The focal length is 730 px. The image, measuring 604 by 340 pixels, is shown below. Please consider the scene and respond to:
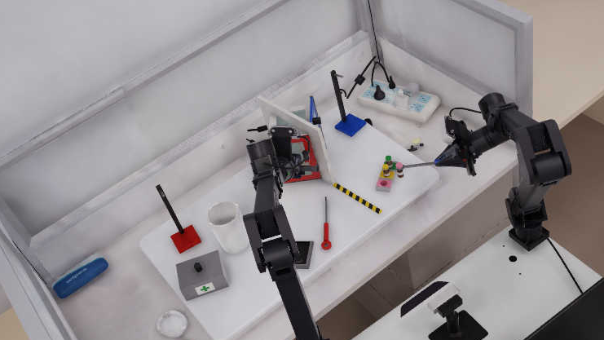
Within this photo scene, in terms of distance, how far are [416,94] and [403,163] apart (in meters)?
0.32

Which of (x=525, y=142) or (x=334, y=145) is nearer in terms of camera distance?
(x=525, y=142)

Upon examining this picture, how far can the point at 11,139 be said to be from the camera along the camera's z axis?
1874mm

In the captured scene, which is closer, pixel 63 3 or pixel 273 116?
pixel 63 3

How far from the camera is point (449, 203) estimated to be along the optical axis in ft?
6.36

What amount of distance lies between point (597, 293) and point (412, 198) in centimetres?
61.5

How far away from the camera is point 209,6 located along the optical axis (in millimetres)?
2033

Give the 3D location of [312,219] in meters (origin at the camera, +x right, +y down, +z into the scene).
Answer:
(0.028, 0.130, 1.925)

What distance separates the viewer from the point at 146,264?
2.02m

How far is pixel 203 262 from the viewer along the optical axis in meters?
1.84

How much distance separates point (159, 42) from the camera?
1994 millimetres

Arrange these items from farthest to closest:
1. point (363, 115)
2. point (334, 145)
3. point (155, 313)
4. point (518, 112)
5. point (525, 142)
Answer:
point (363, 115), point (334, 145), point (155, 313), point (518, 112), point (525, 142)

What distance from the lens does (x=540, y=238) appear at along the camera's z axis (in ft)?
5.70

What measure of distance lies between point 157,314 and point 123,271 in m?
0.20

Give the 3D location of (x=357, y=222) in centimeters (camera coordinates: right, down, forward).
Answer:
(14.2, 13.4, 188.6)

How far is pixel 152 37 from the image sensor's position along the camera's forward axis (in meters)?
1.97

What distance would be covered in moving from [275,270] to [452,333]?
0.48 metres
